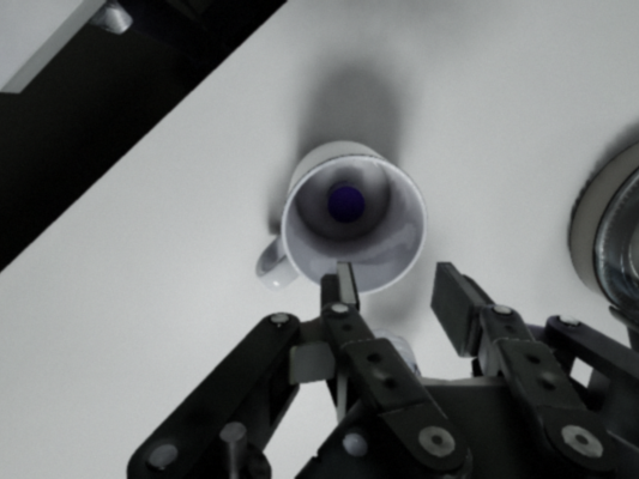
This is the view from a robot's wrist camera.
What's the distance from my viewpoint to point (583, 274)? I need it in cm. The camera is 33.2 cm from point (583, 274).
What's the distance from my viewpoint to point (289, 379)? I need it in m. It's roughly 0.114 m from the lens.
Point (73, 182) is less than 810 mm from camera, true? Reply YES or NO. NO
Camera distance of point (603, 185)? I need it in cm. The camera is 30.2 cm from point (603, 185).
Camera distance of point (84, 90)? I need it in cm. It's roughly 96.9 cm from the lens.
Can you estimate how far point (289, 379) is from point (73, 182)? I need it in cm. Close to 114.4 cm.
